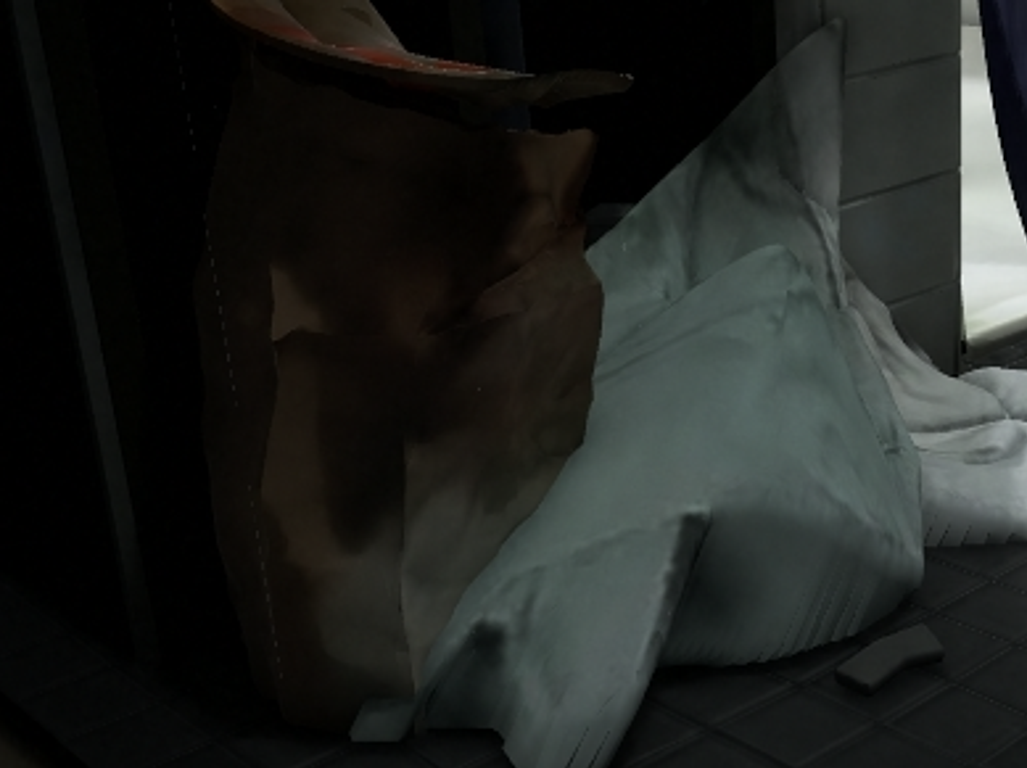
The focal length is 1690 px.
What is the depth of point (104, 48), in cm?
93.1
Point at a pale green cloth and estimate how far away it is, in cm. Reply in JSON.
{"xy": [748, 465], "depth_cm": 78.2}
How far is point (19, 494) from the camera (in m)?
0.910
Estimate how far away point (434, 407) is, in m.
0.725
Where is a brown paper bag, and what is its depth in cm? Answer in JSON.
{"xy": [336, 333], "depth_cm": 70.9}
